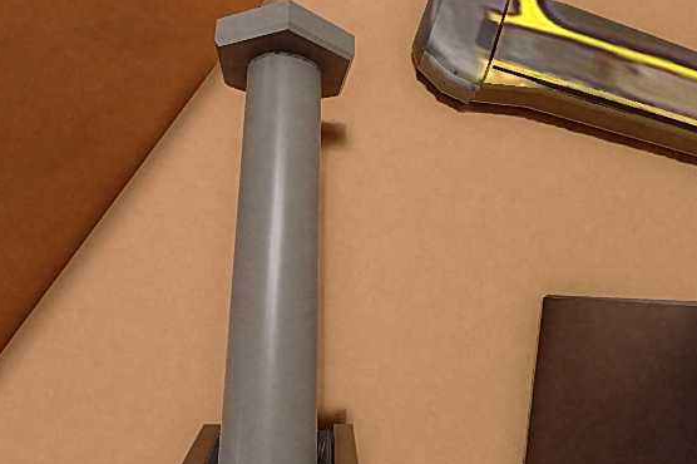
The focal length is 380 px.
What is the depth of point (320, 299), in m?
0.107
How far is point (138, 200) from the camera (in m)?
0.115
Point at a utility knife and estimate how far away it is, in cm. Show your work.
Position in the image: (537, 49)
Endpoints: (570, 120), (595, 13)
Apparent size = √((595 - 570)² + (120 - 13)²) = 110 px
Real size ≈ 3.3 cm
Depth = focal length · real size / apparent size = 380 · 3.3 / 110 = 11.4 cm
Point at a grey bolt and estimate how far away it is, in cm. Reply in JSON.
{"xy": [285, 45], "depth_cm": 7.7}
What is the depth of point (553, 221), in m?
0.113
